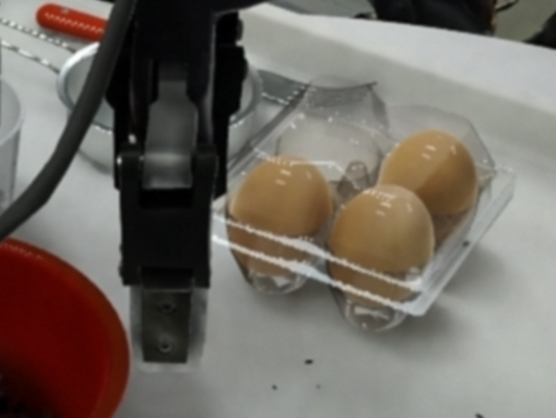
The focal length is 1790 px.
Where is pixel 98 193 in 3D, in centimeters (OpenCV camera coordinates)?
(-8.5, -0.7, 84.0)

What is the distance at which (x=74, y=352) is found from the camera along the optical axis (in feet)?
2.27

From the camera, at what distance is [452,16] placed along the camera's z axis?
2133 millimetres

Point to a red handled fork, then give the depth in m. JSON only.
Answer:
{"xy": [74, 28], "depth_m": 0.949}

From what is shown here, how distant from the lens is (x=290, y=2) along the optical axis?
239.7cm

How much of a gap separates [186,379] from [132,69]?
272mm

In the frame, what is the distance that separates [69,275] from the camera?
69.3cm

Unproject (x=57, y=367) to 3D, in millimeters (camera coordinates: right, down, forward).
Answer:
(-87, 62, 698)

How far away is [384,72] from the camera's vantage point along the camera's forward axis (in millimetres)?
912

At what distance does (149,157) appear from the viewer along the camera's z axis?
470 mm

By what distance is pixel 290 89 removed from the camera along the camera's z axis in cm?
92.3

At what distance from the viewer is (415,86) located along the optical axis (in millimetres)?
906
